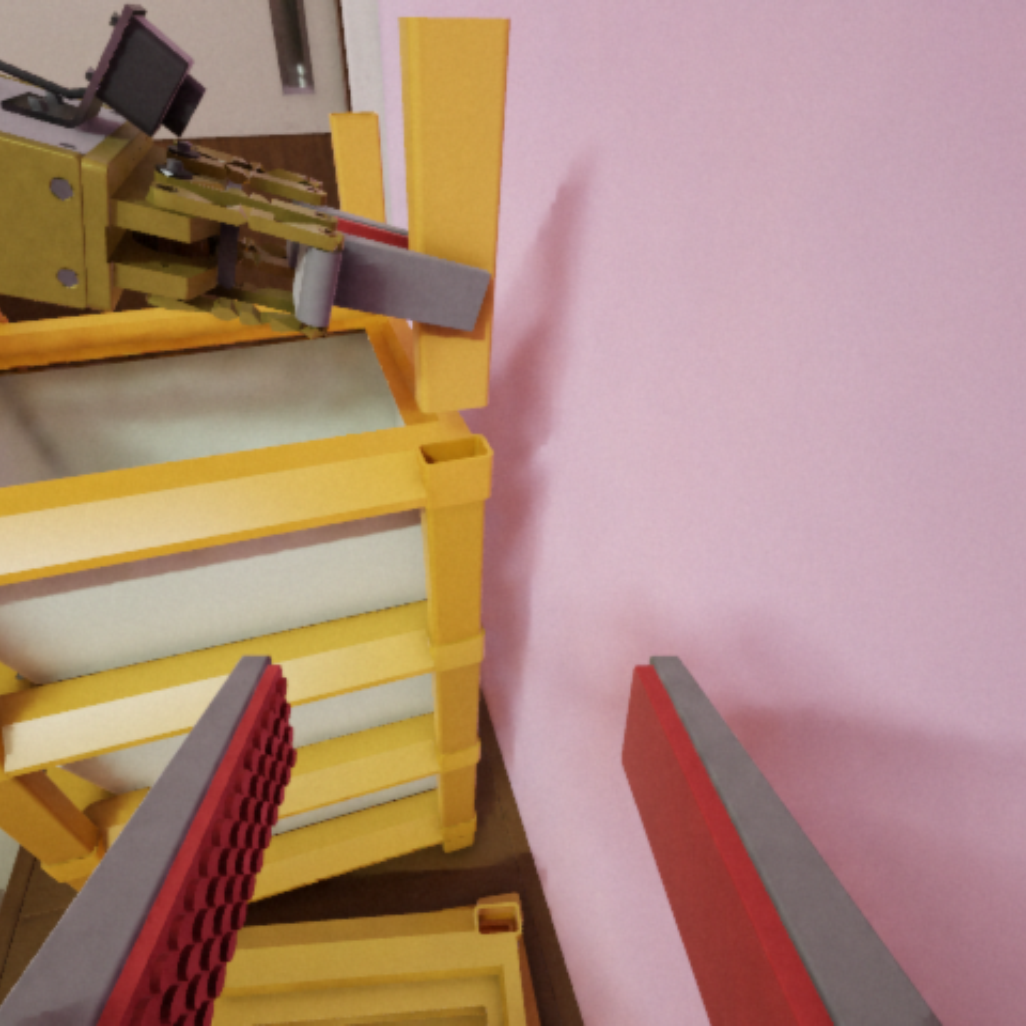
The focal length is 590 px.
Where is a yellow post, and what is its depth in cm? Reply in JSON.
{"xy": [434, 86], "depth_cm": 18.7}
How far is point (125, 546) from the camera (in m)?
0.267
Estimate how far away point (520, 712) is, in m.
0.561
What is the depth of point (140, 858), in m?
0.065
